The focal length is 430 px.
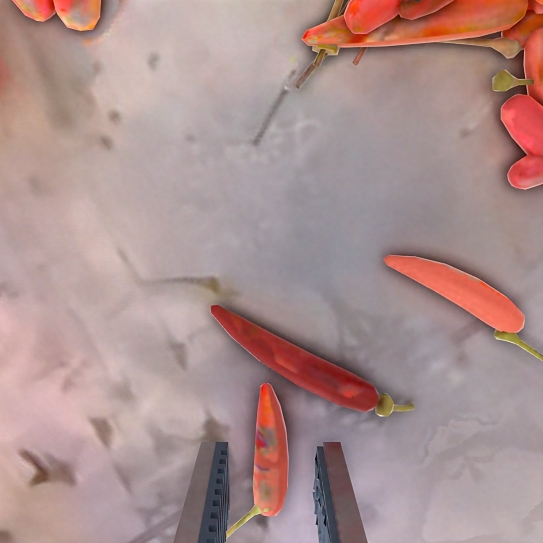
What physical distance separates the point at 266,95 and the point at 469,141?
0.219 feet

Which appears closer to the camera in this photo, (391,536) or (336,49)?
(336,49)

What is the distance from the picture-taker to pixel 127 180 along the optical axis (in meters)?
0.141

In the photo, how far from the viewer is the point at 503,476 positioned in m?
0.169

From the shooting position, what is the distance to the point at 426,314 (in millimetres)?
153

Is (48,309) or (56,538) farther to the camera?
(56,538)

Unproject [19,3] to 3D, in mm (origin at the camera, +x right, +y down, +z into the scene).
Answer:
(-71, -76, 122)

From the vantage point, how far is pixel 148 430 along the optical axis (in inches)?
6.40

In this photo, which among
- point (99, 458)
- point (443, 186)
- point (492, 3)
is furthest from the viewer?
point (99, 458)

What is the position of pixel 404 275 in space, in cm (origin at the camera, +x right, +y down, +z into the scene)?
(4.6, 0.1, 14.9)

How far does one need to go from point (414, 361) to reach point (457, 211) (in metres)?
0.055

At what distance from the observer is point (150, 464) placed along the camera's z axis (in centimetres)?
16.6

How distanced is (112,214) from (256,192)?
0.158 ft

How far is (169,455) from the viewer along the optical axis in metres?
0.165

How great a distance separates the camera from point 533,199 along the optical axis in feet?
0.472

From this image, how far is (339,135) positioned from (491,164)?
2.00 inches

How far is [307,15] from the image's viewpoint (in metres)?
0.130
